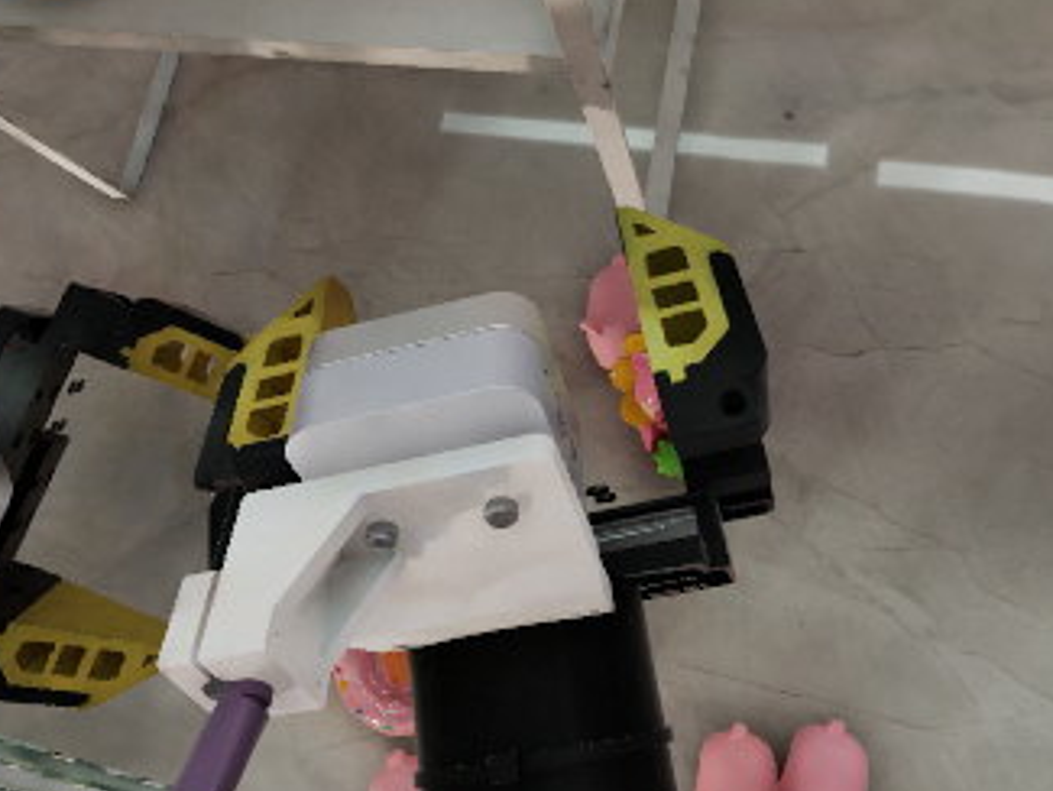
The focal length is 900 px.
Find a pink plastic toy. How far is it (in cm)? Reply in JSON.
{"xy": [814, 786], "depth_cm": 32.5}
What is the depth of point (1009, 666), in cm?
34.8
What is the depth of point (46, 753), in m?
0.43
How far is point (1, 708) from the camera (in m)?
0.42
